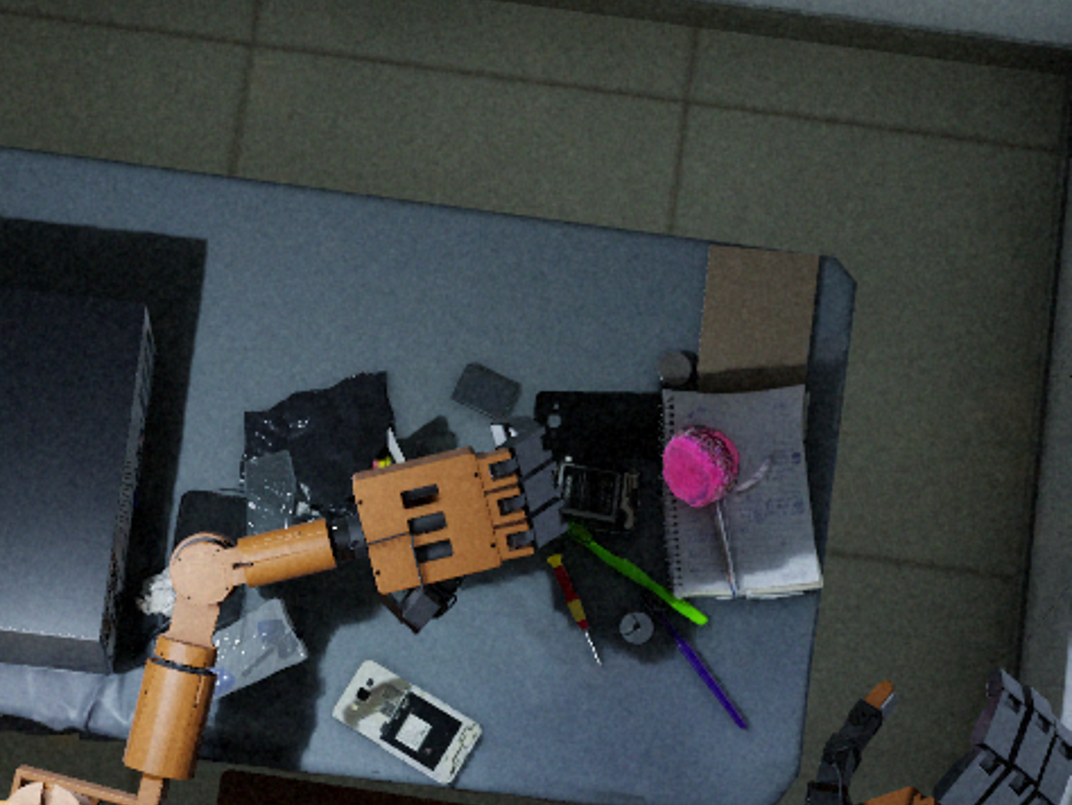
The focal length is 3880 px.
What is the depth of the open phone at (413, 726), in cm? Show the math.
True size ≈ 14.4 cm
Edges: (346, 685), (465, 757)
Size in the image = √((465 − 346)² + (757 − 685)²) = 139 px
Depth = focal length × true size ÷ size in the image = 3880 × 14.4 ÷ 139 = 402.0 cm
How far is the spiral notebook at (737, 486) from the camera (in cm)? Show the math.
True size ≈ 21.8 cm
Edges: (731, 393), (746, 598)
Size in the image = √((746 − 731)² + (598 − 393)²) = 206 px
Depth = focal length × true size ÷ size in the image = 3880 × 21.8 ÷ 206 = 410.6 cm
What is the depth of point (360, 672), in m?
4.037
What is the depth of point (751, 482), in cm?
407.5
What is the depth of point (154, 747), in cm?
380.9
